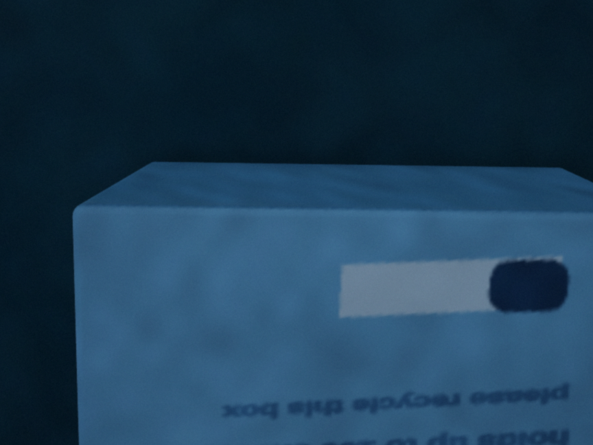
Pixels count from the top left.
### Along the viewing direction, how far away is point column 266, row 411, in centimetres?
About 12.9 centimetres

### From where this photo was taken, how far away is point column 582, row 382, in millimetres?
About 127 millimetres

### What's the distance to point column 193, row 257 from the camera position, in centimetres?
About 12.6 centimetres

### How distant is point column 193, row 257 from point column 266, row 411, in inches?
About 0.8 inches

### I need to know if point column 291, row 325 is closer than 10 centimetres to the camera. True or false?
False

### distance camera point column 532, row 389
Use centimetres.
About 12.7 centimetres

